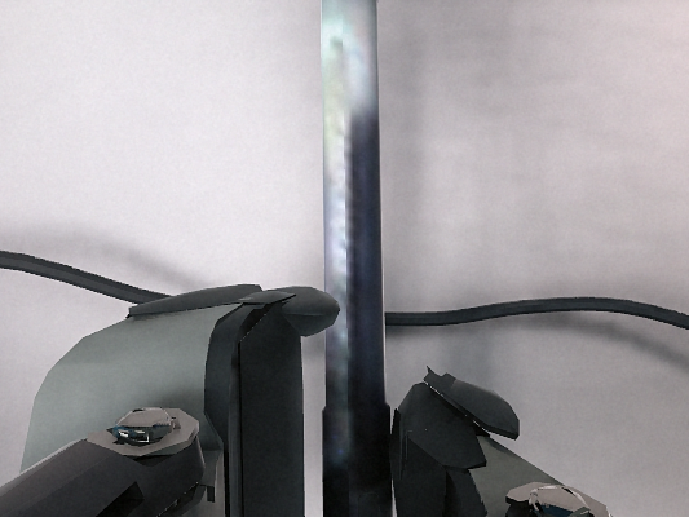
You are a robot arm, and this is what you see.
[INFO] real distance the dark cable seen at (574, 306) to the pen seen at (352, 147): 7.9 cm.
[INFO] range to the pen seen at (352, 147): 9.5 cm.
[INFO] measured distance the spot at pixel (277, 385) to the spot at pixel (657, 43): 15.4 cm.
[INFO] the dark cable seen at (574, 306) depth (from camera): 13.9 cm.
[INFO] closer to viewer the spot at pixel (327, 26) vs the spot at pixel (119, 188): The spot at pixel (327, 26).
